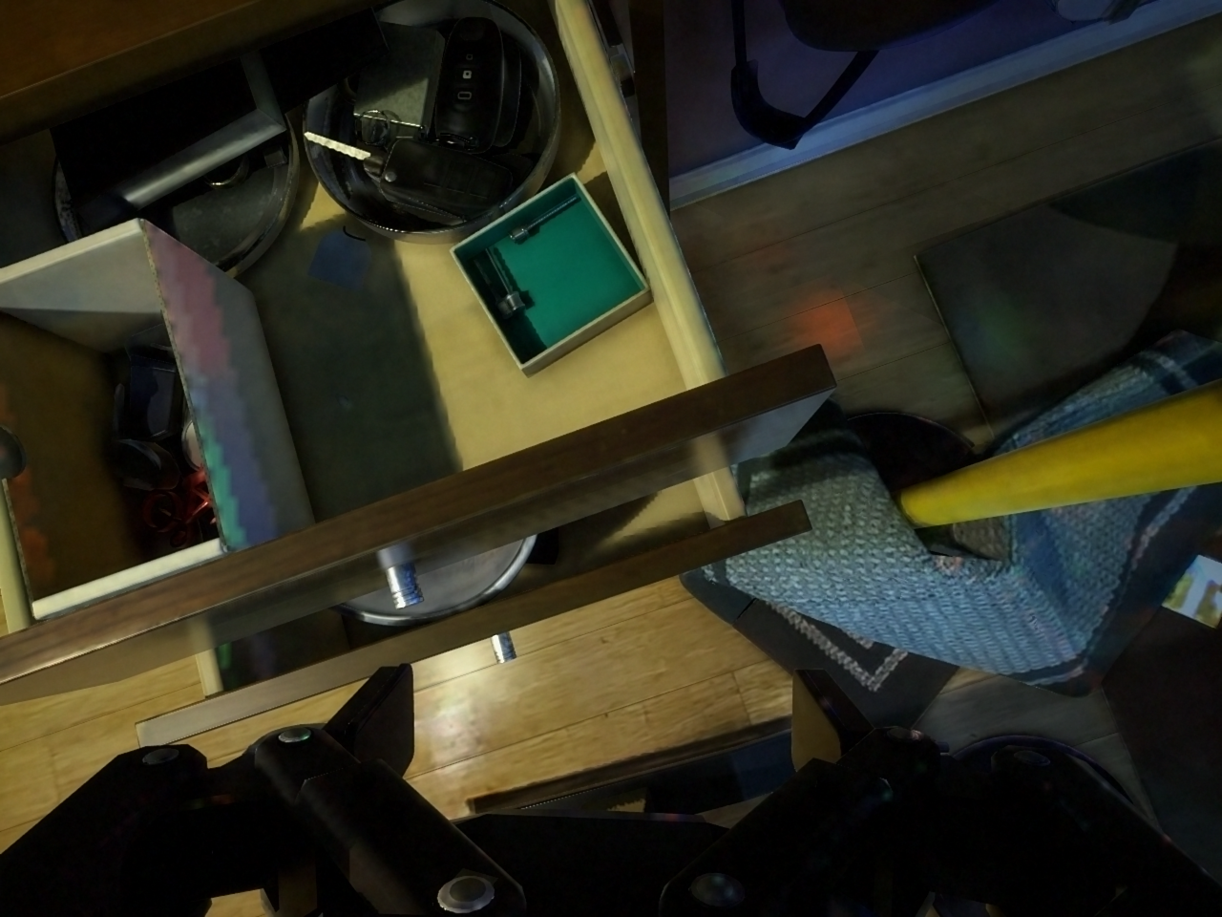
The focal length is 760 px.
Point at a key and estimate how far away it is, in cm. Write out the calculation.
Location: (467, 188)
Endpoints: (410, 206), (419, 141)
Span in the image = √((419 − 410)² + (206 − 141)²) = 66 px
Physical span ≈ 3.1 cm
Distance = focal length × physical span / span in the image = 760 × 3.1 / 66 = 35.7 cm
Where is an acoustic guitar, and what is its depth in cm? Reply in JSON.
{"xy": [929, 19], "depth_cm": 80.3}
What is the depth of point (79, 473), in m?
0.342
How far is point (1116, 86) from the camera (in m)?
1.365
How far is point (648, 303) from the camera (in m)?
0.368
